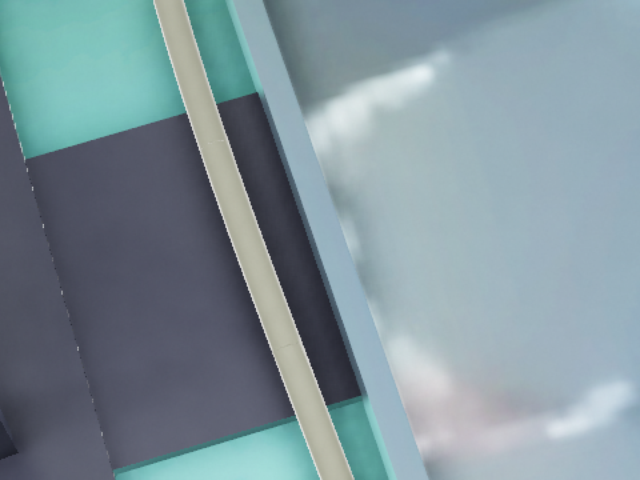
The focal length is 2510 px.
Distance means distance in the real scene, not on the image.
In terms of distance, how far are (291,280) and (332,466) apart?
0.035 m

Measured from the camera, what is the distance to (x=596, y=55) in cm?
45.4

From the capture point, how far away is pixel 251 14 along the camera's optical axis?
0.445m

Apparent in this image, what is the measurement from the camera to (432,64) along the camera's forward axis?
17.87 inches

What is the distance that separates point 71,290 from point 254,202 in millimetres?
36

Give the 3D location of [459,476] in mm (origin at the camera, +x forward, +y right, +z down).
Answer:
(428, 24, 40)

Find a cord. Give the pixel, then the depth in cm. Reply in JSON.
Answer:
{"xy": [227, 188], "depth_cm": 44.0}

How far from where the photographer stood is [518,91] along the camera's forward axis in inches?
17.78

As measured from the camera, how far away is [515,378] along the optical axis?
43.4 centimetres

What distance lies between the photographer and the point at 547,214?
0.444m

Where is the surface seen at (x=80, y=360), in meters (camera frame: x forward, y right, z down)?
(0.436, -0.042, 0.021)

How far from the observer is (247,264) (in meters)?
0.436

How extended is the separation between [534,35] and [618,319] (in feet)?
0.183

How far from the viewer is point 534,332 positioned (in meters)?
0.436
